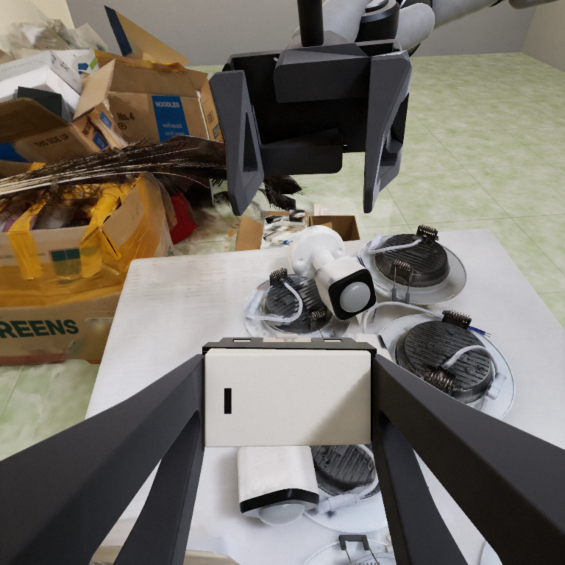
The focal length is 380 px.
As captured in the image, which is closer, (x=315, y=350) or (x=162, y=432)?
(x=162, y=432)

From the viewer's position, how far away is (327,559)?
0.260 metres

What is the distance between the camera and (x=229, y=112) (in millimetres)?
195

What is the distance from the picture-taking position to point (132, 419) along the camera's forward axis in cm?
5.8

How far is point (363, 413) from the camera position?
0.296 feet

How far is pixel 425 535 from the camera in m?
0.074

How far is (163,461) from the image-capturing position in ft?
0.272

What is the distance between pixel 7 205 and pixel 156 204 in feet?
1.213

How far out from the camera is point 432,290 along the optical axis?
0.399 m

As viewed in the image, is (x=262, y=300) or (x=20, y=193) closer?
(x=262, y=300)

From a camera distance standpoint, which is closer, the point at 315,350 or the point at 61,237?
the point at 315,350

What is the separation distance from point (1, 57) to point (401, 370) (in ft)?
6.209

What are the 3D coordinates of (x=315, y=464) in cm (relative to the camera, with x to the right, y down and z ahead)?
(2.4, 13.6, 28.5)

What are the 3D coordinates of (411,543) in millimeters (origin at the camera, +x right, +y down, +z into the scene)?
(25, 50, 73)

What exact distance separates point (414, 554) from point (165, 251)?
1.050 m

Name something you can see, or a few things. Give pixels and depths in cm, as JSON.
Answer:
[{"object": "off-white rectangular box", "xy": [294, 389], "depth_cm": 9.0}, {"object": "downlight", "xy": [415, 272], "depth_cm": 39.1}, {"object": "white motion sensor", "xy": [283, 478], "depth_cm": 24.6}]

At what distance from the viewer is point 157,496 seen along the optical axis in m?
0.078

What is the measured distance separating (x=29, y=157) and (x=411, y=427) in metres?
1.195
